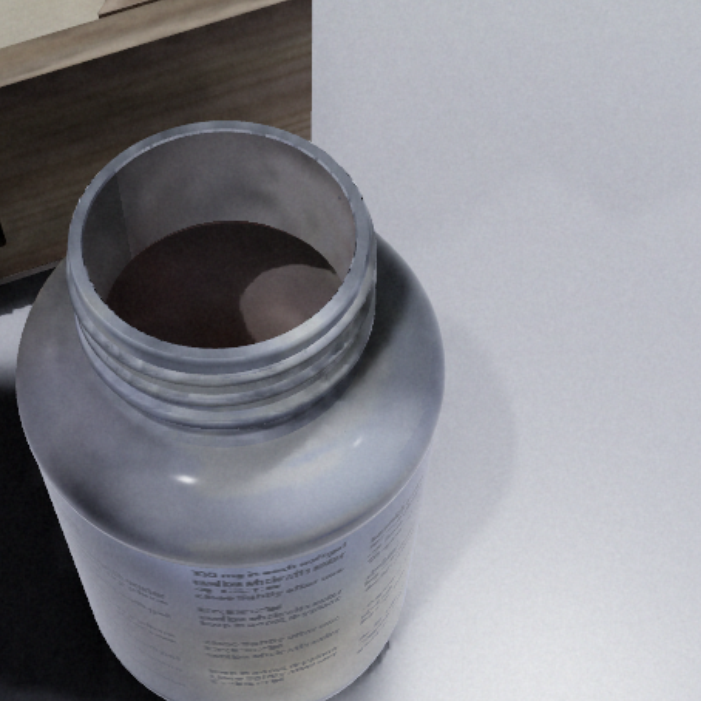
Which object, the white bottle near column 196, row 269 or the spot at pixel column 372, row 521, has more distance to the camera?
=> Looks like the white bottle near column 196, row 269.
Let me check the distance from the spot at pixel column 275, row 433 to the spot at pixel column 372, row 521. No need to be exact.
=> Just about 0.02 metres.
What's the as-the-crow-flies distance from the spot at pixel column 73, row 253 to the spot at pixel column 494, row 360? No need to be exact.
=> That's roughly 0.12 metres.
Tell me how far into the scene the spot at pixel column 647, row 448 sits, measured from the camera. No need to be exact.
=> It's about 0.25 metres away.
